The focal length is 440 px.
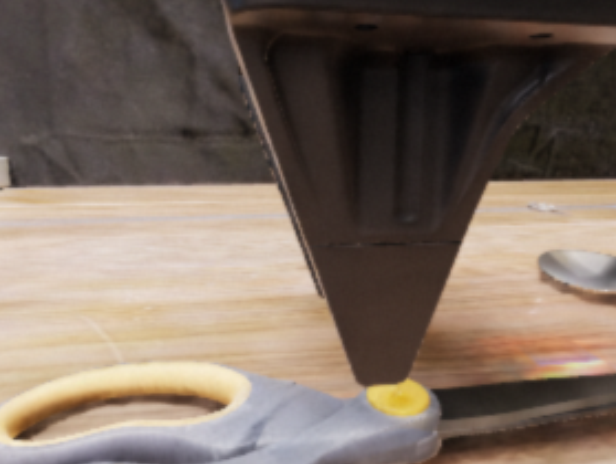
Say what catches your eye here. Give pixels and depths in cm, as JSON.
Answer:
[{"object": "spoon", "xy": [595, 268], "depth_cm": 25.4}]

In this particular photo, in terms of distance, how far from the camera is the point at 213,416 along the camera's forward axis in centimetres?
11.8

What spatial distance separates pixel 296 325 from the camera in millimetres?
199

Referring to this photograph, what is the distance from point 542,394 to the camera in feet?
0.417

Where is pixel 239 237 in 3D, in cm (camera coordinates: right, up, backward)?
(-5.3, -0.1, -35.8)

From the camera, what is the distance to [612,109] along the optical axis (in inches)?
30.70

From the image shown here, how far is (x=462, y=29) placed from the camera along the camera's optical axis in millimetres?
53

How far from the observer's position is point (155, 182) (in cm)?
69.0

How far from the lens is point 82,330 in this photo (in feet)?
0.647

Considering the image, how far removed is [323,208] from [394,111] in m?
0.020

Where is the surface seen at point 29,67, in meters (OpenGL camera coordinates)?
(-0.396, 0.241, -0.627)

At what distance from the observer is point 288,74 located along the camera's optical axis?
0.061 meters

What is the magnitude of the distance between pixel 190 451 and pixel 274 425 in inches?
0.80

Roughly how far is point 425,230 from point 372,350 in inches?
1.07

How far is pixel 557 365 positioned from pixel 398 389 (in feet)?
0.260
